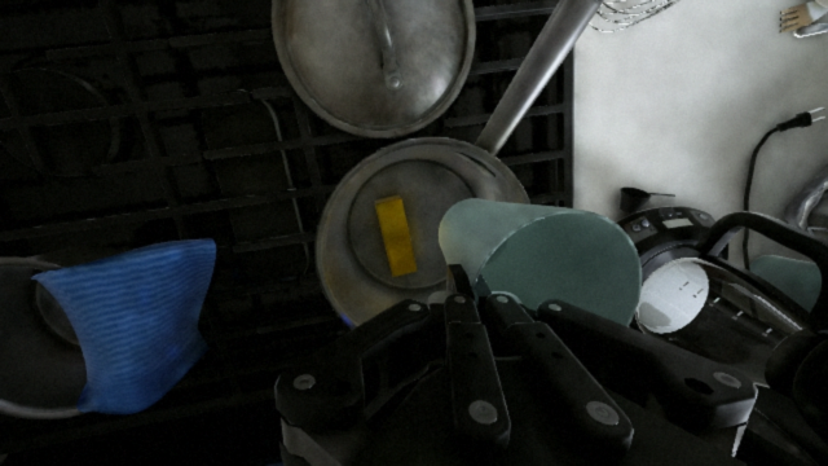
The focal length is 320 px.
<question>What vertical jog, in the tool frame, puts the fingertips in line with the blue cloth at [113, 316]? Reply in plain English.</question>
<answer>The TCP, moving up or down in the tool frame to center on the blue cloth at [113, 316], needs to go 7cm down.</answer>
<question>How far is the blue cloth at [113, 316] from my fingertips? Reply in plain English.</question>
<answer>Distance from the fingertips to the blue cloth at [113, 316]: 30cm.</answer>
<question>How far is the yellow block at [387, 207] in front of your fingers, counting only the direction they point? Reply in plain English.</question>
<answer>Ignoring sideways offset, the yellow block at [387, 207] is ahead of the fingertips along the approach axis by 17cm.</answer>
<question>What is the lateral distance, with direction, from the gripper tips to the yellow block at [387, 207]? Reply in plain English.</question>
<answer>The side-to-side move that centers the gripper on the yellow block at [387, 207] is 5cm left.</answer>
